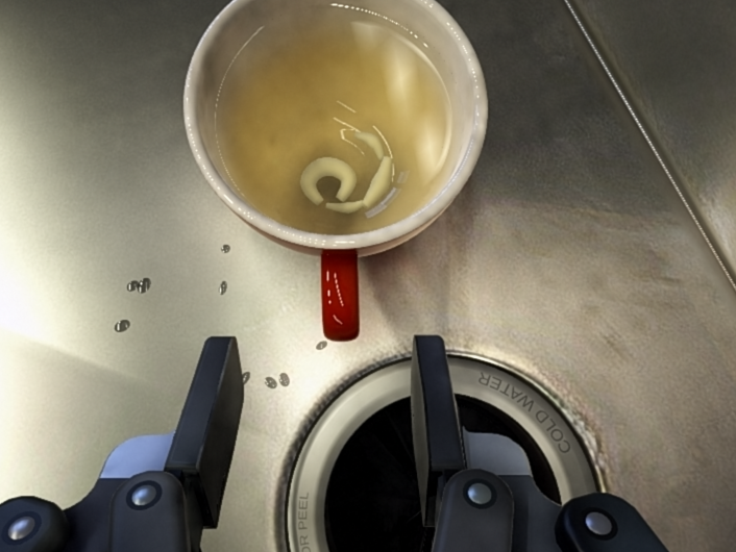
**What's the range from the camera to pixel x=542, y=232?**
Roughly 23.5 cm.

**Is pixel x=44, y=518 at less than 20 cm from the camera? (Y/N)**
Y.

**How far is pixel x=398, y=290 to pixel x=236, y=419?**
It comes to 10.8 cm.

